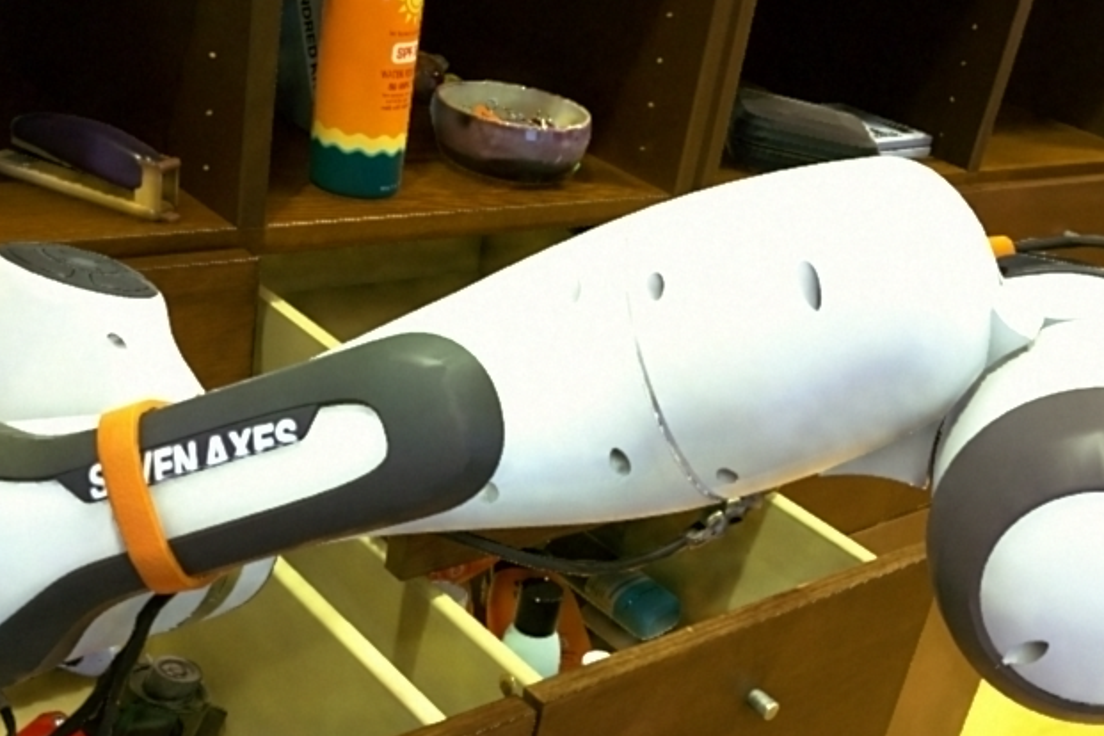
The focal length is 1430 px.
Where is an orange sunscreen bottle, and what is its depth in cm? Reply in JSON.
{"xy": [374, 79], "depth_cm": 85.9}
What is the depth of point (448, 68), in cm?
120.7
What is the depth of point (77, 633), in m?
0.52
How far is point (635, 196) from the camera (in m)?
1.02
